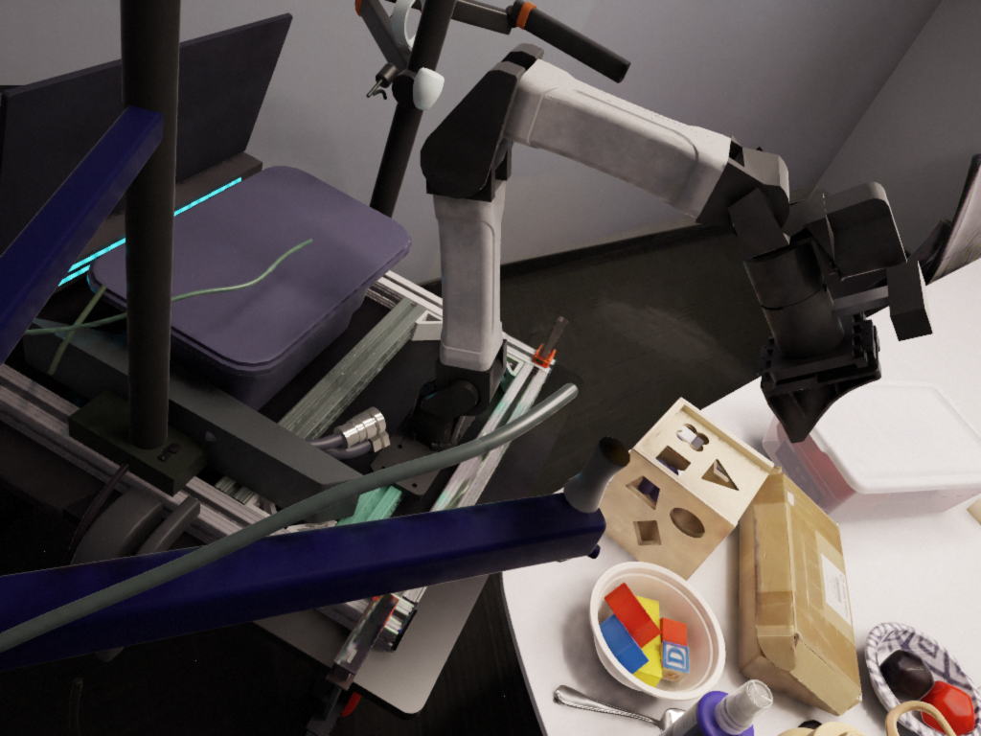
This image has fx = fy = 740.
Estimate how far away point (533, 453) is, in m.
0.994
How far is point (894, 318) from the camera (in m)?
0.599
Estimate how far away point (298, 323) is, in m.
0.778
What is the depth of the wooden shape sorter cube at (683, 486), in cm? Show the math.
Actual size ≈ 19.5 cm
Endpoints: (633, 556), (725, 429)
Apparent size = sqrt((725 - 633)^2 + (556 - 429)^2) = 157 px
Distance from the camera = focal length * actual size / apparent size = 740 * 19.5 / 157 = 91.9 cm
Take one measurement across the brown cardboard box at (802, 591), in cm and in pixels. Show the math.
Actual size ≈ 13.9 cm
Endpoints: (739, 599), (847, 586)
Apparent size = sqrt((847 - 739)^2 + (599 - 586)^2) = 109 px
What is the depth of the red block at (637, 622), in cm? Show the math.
Actual size ≈ 6.4 cm
Endpoints: (613, 590), (651, 640)
Apparent size = sqrt((651 - 613)^2 + (640 - 590)^2) = 63 px
Distance from the camera = focal length * actual size / apparent size = 740 * 6.4 / 63 = 75.2 cm
